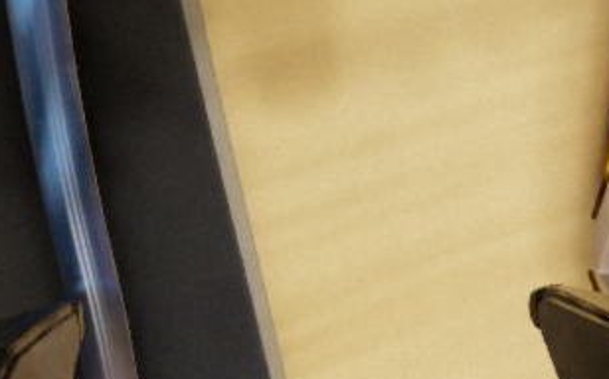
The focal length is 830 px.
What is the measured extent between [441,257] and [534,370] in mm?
35

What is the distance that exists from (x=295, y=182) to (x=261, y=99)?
1.8cm

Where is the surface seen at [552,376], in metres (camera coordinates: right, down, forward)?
(0.053, 0.040, 0.189)

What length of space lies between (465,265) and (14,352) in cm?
11.5

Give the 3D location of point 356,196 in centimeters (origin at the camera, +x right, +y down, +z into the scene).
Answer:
(1.0, 0.1, 16.6)

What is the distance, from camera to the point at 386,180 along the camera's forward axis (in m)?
0.17

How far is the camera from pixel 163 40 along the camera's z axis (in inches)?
5.70

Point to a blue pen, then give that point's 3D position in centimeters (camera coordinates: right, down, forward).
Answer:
[58,125], at (-4.1, -1.1, 13.5)

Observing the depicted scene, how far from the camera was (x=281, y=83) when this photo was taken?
0.511 feet

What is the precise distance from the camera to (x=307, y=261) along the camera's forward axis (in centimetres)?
16.8

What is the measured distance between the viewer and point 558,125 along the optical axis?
171 millimetres

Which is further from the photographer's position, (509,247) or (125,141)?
(509,247)

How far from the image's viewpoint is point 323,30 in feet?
0.51

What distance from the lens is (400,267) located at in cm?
17.3

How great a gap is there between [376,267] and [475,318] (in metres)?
0.03

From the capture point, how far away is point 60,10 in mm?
132
